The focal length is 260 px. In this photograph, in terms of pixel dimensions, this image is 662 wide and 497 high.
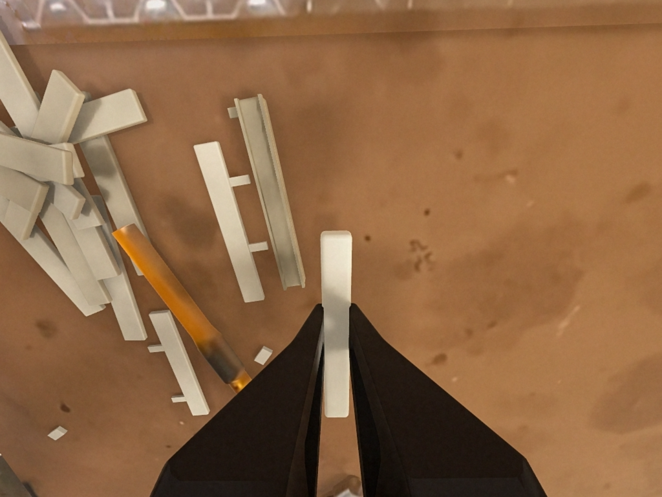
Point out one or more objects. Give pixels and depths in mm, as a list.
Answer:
- white tabbed strip [174, 345]: 162 mm
- white plastic strip [203, 153]: 122 mm

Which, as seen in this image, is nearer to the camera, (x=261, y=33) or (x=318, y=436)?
(x=318, y=436)

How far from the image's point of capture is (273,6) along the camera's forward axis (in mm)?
101

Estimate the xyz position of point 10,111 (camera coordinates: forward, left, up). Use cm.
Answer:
(10.8, 13.2, 5.6)

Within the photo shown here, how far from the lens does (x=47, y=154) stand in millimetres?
98

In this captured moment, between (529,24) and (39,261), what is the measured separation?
0.258 m

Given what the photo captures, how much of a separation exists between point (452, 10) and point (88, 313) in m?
0.236

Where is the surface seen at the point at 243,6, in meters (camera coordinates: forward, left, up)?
(0.101, 0.034, 0.094)

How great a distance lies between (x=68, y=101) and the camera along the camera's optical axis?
0.100m

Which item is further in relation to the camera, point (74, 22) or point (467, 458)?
point (74, 22)

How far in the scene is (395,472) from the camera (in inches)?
1.65

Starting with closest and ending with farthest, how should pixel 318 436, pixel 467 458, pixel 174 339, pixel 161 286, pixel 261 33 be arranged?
pixel 467 458, pixel 318 436, pixel 261 33, pixel 161 286, pixel 174 339

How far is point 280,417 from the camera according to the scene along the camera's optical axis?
0.047m

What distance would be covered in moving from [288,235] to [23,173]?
11.0 cm

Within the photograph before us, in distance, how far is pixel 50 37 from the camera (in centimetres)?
10.5

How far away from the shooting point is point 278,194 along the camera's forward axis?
0.125 metres

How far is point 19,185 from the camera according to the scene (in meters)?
0.106

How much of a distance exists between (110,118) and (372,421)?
0.158 metres
